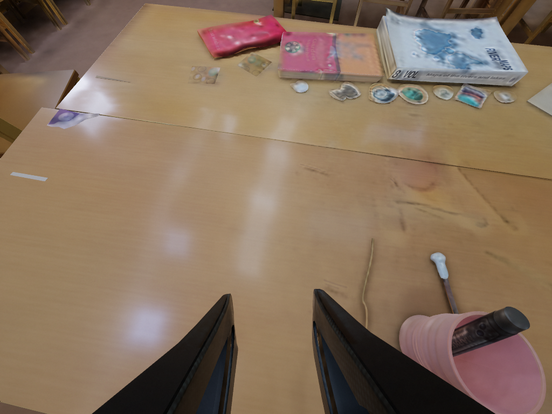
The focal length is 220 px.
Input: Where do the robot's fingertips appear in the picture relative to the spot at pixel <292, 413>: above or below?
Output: above
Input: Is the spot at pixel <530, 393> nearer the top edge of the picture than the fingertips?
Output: no
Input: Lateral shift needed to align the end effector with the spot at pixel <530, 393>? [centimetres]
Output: right by 21.7 cm
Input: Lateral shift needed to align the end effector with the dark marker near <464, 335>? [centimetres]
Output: right by 18.7 cm
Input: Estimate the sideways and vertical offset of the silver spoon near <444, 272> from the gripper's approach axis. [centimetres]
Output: right by 24.8 cm, down by 12.3 cm
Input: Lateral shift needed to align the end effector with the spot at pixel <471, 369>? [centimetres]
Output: right by 21.8 cm
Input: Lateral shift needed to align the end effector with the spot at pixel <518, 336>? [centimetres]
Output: right by 22.3 cm
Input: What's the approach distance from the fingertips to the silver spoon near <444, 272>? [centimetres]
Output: 17.2 cm
